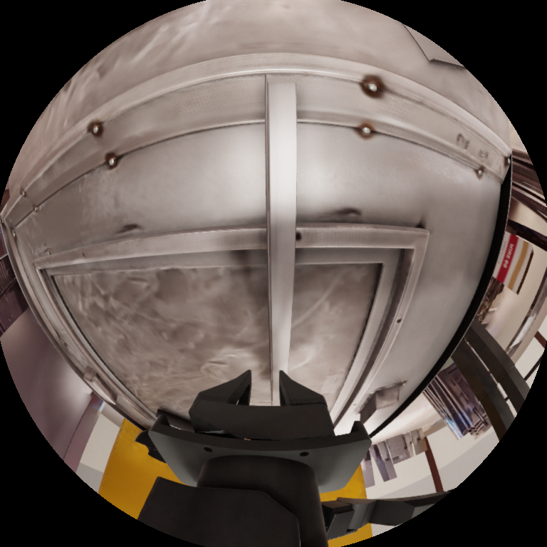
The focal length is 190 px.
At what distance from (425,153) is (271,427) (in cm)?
22.5

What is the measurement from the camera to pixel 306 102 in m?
0.095

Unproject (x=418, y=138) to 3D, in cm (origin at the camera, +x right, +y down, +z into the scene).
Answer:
(12.1, -11.3, 10.2)

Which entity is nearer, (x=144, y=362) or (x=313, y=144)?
(x=313, y=144)

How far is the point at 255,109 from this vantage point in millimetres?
100

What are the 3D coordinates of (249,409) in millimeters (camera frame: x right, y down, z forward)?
(-12, 67, 79)

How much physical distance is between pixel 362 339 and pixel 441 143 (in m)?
0.226

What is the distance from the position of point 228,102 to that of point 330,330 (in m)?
0.231

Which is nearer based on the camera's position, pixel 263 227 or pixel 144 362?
pixel 263 227

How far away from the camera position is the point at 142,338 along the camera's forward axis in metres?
0.218

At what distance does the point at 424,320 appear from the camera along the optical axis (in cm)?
19.5

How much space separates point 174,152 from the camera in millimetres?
117

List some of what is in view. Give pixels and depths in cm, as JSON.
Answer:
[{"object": "long silver metal strip", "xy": [283, 95], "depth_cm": 8.8}, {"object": "grey metal panel", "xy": [149, 200], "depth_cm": 13.4}]

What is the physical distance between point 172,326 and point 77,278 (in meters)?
0.172

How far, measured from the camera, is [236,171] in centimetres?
12.7

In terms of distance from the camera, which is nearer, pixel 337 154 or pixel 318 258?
pixel 337 154

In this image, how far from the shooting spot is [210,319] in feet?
0.643

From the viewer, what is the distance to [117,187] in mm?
125
